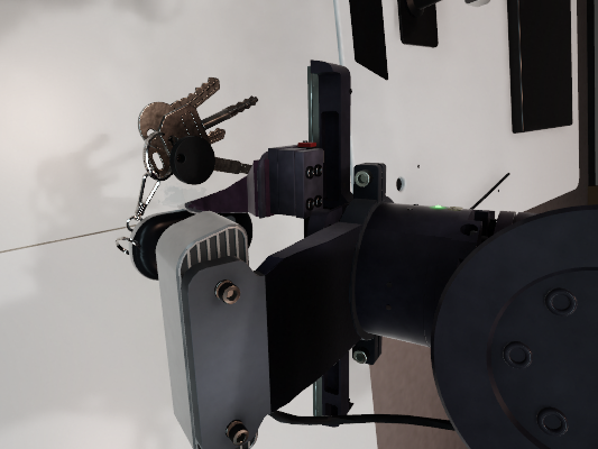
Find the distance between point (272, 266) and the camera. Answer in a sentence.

The z-distance from the camera to point (272, 266) is 0.127 m.

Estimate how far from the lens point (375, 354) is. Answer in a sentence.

Point (375, 354) appears at a camera distance of 0.195 m.

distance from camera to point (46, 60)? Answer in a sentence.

In camera coordinates, point (46, 60) has a depth of 0.286 m.

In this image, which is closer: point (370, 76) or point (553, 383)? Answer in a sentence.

Of point (370, 76) and point (553, 383), the lower depth value goes to point (553, 383).

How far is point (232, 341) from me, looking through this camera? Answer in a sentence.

The distance from the camera to point (232, 341) is 0.123 m.

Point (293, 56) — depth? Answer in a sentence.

The distance between the lens and point (293, 56) is 0.433 m.

